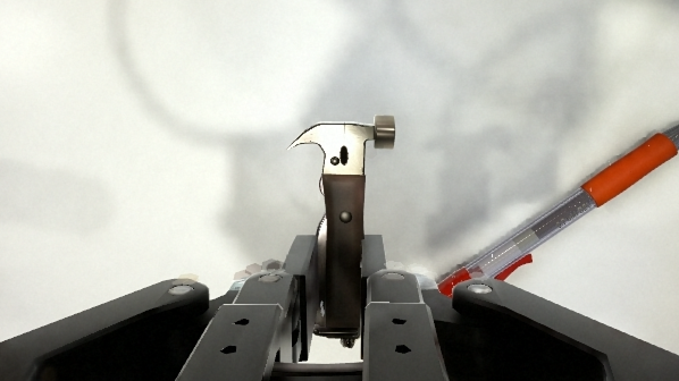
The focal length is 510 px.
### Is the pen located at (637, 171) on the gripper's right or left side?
The pen located at (637, 171)? right.

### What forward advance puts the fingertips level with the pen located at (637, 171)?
The pen located at (637, 171): 0.047 metres.

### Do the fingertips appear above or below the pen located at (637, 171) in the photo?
In the photo, the fingertips are below the pen located at (637, 171).

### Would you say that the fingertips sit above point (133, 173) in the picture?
No.

